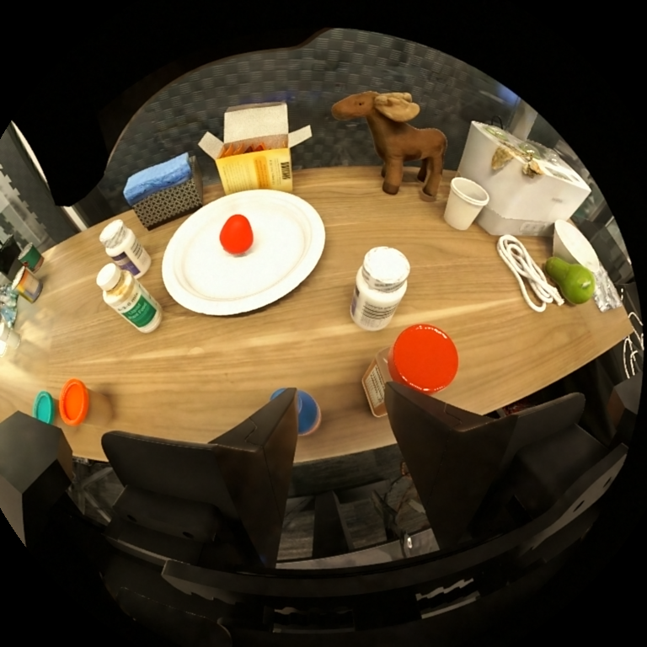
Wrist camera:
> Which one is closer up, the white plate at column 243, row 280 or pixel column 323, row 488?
The white plate at column 243, row 280.
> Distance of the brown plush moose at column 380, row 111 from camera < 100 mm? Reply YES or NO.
NO.
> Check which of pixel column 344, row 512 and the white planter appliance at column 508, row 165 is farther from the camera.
Pixel column 344, row 512.
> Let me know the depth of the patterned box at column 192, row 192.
324 mm.
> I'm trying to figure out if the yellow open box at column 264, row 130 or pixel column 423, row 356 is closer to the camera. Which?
Pixel column 423, row 356.
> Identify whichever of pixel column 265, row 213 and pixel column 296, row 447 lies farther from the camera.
Pixel column 265, row 213.
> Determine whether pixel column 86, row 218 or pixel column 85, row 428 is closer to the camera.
Pixel column 85, row 428.
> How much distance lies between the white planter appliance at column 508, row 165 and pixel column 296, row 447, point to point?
432 mm.
